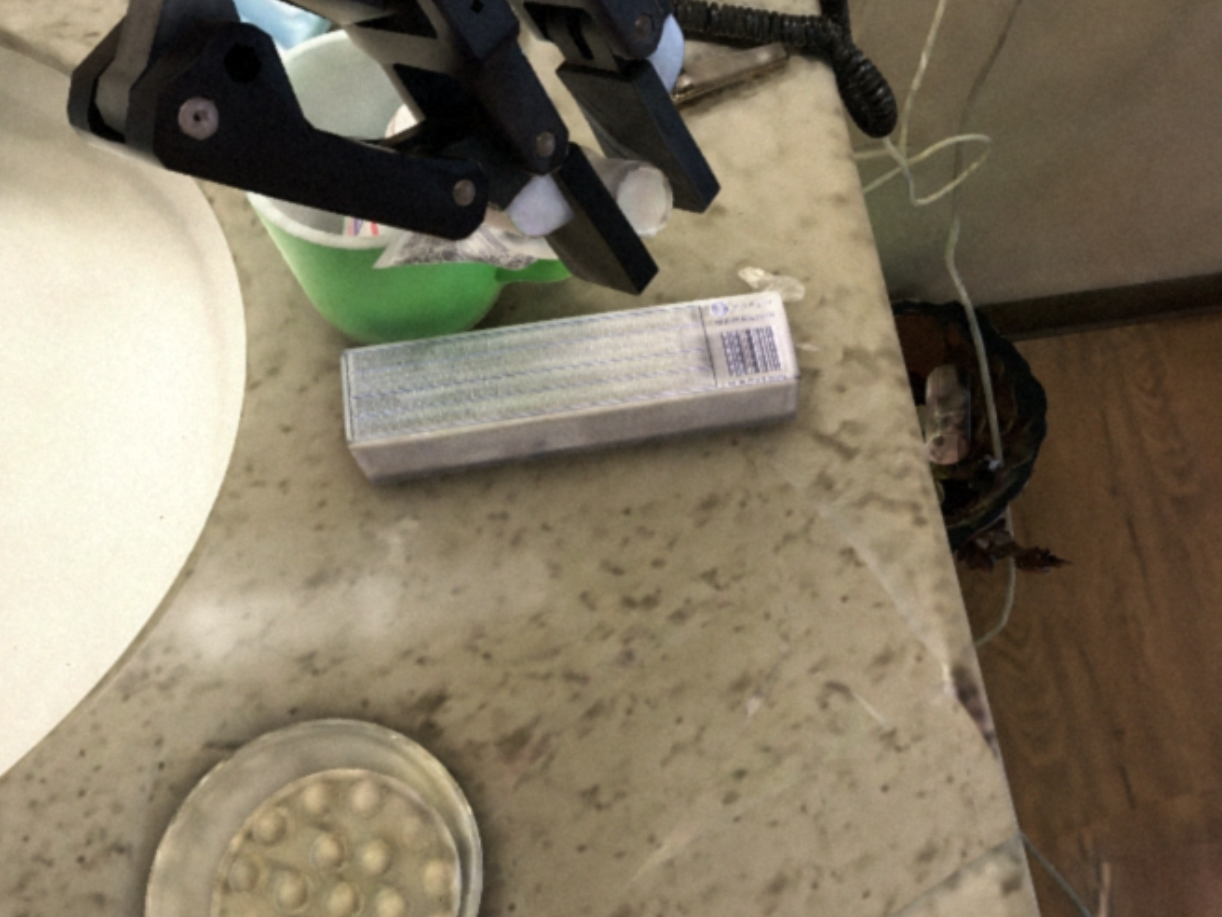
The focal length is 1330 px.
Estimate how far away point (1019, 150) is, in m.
1.066
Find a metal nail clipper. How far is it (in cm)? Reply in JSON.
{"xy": [738, 68], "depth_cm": 50.5}
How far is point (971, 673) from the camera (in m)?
0.431
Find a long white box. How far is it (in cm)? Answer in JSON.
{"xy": [393, 384], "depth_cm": 41.8}
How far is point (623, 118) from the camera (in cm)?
25.8
